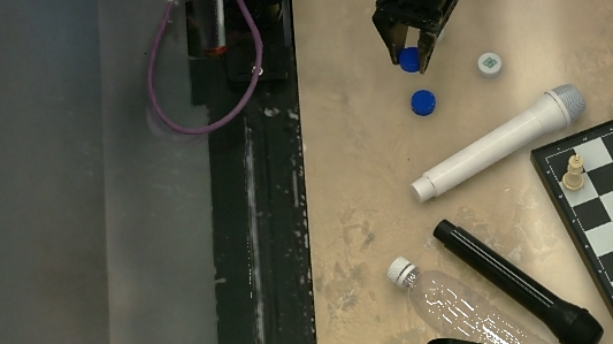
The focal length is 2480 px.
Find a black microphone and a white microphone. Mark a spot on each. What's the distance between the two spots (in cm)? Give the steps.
Black microphone: pixel (561, 315), depth ≈ 281.4 cm
White microphone: pixel (485, 152), depth ≈ 291.8 cm
Gap in the image plane ≈ 20.7 cm
Depth gap = 291.8 - 281.4 = 10.4 cm
Distance = √(gap in the image plane² + depth gap²) = √(20.7² + 10.4²) = 23.2 cm
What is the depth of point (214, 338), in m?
2.83
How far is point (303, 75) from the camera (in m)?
3.00
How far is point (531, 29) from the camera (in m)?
3.04
